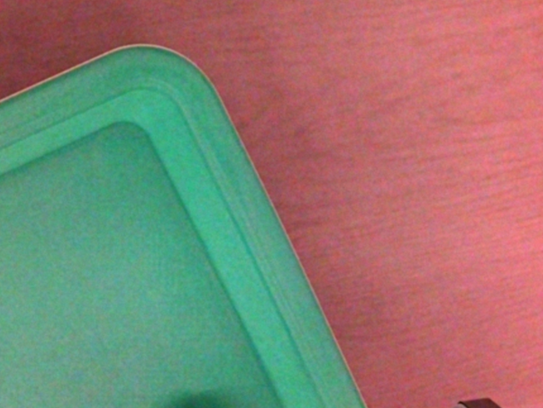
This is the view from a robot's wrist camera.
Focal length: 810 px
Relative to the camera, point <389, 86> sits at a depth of 41 centimeters.
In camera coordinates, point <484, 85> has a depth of 42 centimeters.
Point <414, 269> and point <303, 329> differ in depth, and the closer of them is point <303, 329>.
